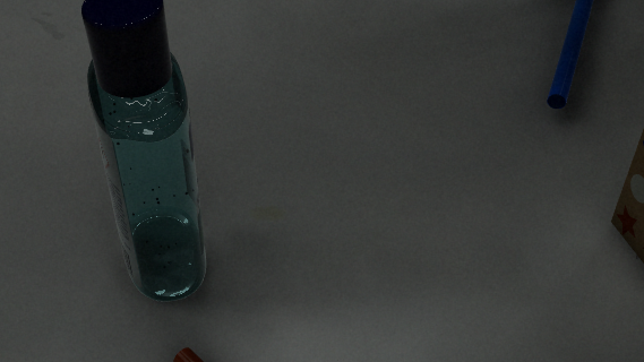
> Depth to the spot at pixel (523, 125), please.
16.2 inches
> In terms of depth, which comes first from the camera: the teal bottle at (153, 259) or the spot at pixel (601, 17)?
the teal bottle at (153, 259)
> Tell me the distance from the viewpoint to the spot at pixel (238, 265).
13.8 inches
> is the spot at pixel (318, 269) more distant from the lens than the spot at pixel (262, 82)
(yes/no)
no
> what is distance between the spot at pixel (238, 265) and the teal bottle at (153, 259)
1.7 inches
